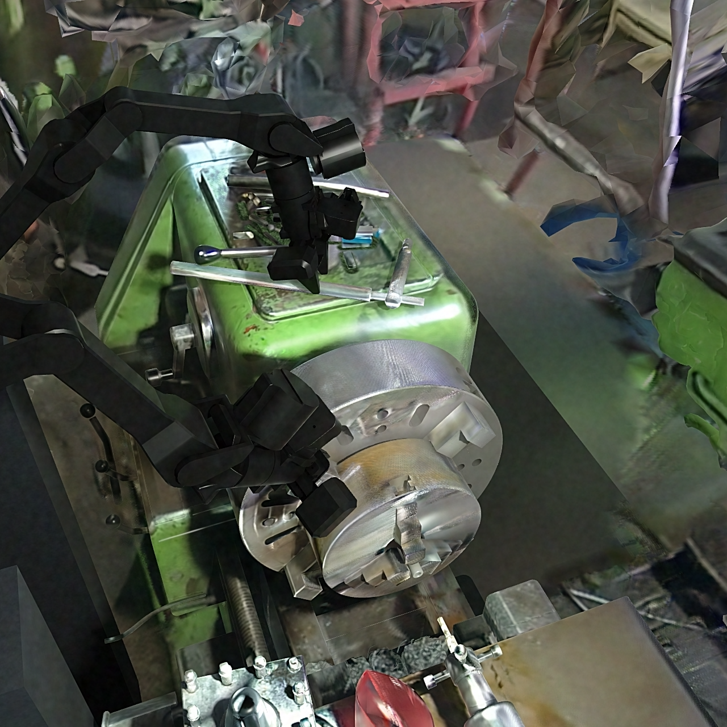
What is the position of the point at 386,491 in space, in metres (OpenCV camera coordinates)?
(0.029, 0.159, 0.953)

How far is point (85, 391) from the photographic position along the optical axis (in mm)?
617

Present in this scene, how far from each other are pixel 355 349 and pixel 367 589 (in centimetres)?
33.7

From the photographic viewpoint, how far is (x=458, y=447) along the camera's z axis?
3.414 ft

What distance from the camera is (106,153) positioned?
0.882m

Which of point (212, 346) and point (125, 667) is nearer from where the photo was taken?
point (212, 346)

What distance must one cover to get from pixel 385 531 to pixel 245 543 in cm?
20.7

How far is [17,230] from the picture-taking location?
0.926 meters

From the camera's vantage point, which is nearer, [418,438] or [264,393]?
[264,393]

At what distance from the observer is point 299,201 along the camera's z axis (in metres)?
1.022

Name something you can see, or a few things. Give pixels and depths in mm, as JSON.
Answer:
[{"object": "metal machine control", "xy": [186, 334], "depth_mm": 1305}, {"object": "long metal bar", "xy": [397, 279], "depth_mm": 1148}, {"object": "tailstock drill chuck", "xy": [467, 667], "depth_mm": 887}, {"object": "metal gear lever", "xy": [201, 254], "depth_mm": 1138}]

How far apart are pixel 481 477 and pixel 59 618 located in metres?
0.799

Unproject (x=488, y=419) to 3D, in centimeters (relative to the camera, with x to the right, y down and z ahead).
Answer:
(17.4, 7.8, 107.6)

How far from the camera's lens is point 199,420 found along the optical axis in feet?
2.399

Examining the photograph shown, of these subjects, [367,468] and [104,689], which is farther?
[104,689]

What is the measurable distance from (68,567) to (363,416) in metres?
0.648

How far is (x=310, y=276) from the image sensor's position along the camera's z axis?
1.018 metres

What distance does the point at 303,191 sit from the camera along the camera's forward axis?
1017 mm
